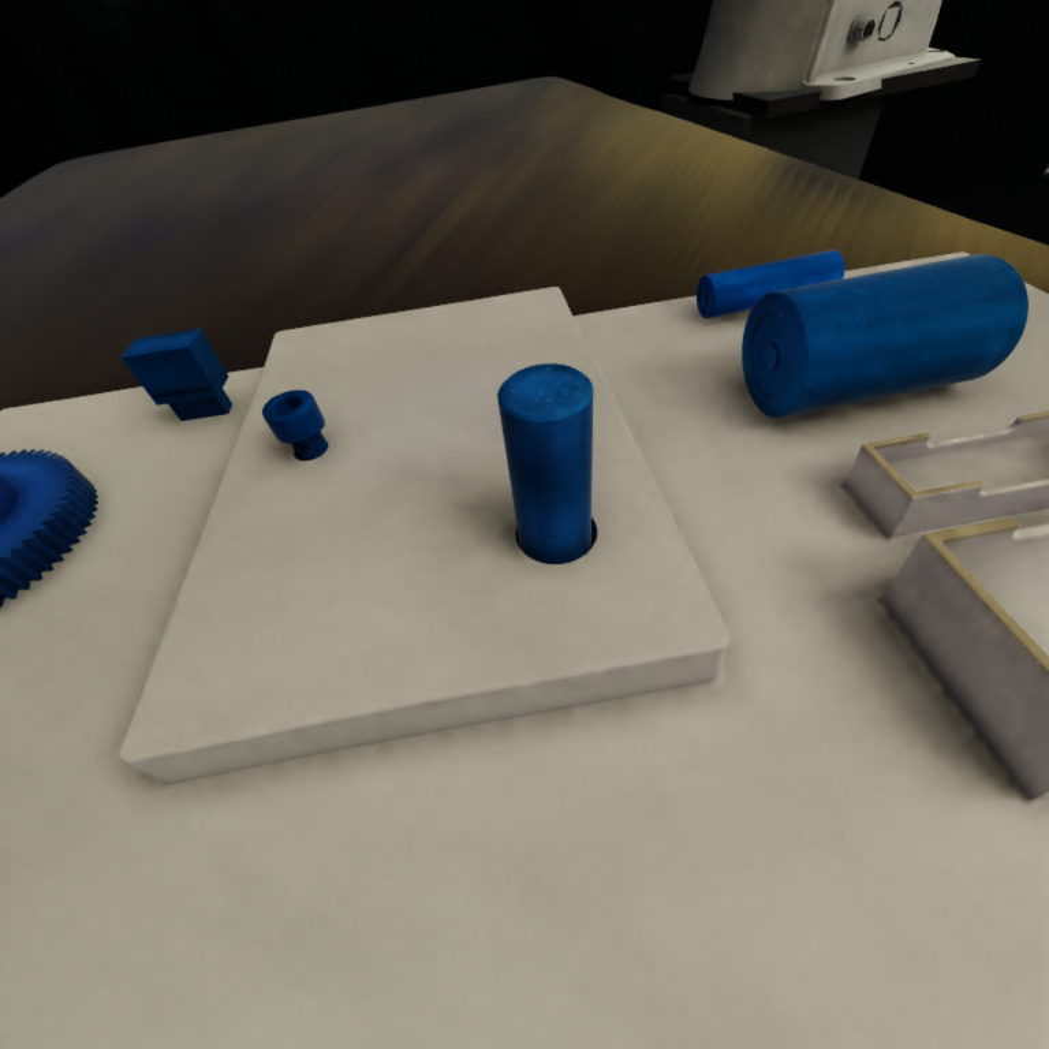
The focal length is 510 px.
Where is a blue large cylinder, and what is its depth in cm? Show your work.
Pixel: (799, 342)
Opposite edges: (873, 273), (897, 394)
Apparent size = sqrt((897 - 873)^2 + (394 - 273)^2) = 123 px
Actual size ≈ 3.2 cm
Distance from the camera = focal length * actual size / apparent size = 510 * 3.2 / 123 = 13.3 cm
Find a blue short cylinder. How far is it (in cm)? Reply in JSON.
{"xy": [559, 491], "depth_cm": 8.8}
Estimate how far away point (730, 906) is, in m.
0.074
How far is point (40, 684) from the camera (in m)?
0.110
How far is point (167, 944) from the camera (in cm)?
7.8
